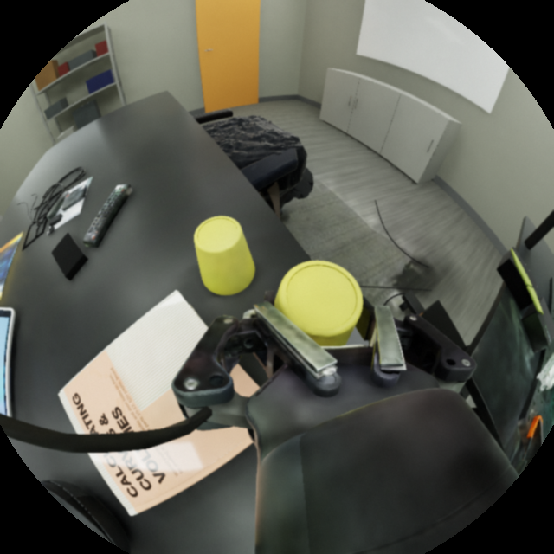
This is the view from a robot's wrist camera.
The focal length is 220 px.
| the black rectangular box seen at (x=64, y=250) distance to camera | 29.1 centimetres |
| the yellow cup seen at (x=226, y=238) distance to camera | 22.9 centimetres |
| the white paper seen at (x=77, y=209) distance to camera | 37.6 centimetres |
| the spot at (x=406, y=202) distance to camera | 156.0 centimetres |
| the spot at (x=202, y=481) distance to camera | 16.2 centimetres |
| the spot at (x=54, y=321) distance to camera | 23.7 centimetres |
